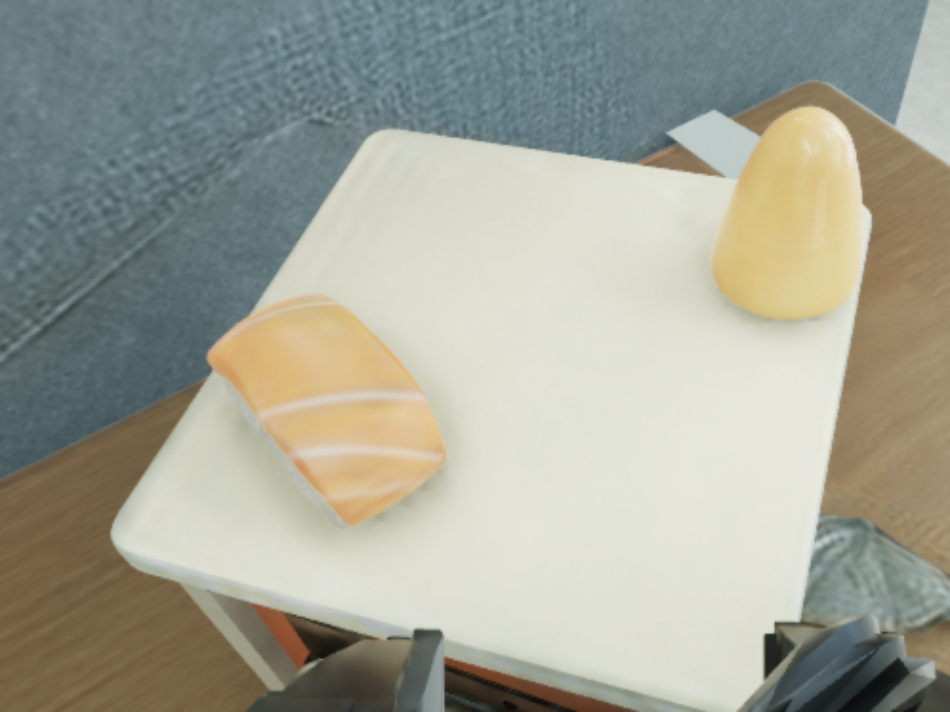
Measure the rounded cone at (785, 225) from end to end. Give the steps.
Real size ~ 4.6 cm
Edge pixels: (785, 112), (785, 318)
Apparent size = 318 - 112 = 206 px
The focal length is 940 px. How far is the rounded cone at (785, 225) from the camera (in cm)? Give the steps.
Depth = focal length * real size / apparent size = 940 * 4.6 / 206 = 21.0 cm
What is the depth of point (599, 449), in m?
0.208
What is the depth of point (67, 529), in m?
0.324
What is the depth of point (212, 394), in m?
0.222
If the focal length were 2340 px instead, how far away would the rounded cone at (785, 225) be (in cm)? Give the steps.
Depth = focal length * real size / apparent size = 2340 * 4.6 / 206 = 52.3 cm
